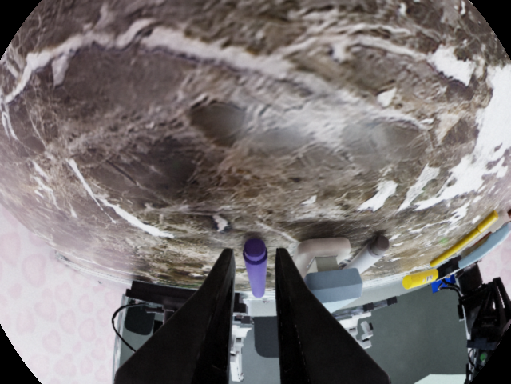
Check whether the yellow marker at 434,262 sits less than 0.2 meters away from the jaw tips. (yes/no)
No.

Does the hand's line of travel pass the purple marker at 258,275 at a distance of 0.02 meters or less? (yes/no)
No.

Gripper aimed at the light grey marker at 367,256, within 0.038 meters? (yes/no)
No.

